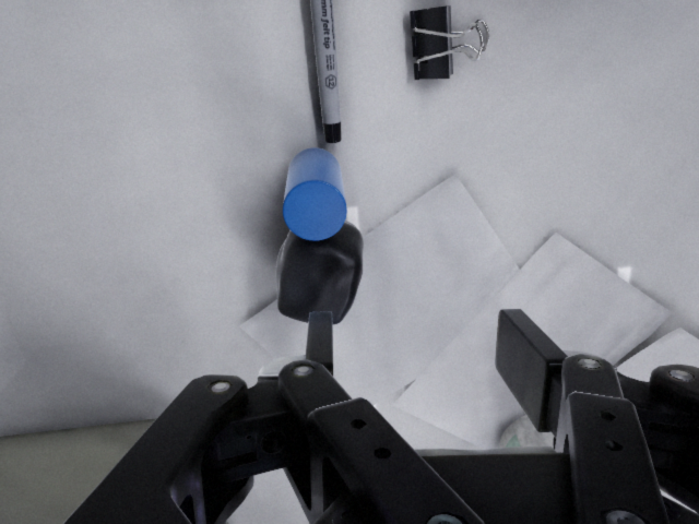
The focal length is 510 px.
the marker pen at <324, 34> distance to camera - 0.25m
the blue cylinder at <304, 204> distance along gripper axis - 0.08m
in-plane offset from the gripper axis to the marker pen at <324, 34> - left by 0.03m; up by 0.11m
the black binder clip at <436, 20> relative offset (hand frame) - right by 0.03m; up by 0.11m; forward by 0.11m
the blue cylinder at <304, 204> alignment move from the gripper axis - left by 0.04m; up by 0.03m
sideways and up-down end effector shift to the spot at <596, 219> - right by 0.14m; up by 0.01m
